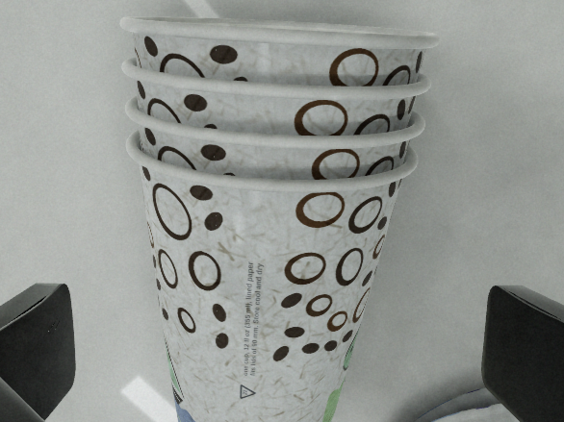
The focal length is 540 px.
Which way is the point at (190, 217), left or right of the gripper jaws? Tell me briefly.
Confirmed: left.
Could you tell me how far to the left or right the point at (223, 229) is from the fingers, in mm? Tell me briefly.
Around 12 mm left.
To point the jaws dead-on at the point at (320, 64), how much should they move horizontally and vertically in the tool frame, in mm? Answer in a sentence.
Move 11 mm right and 57 mm up.
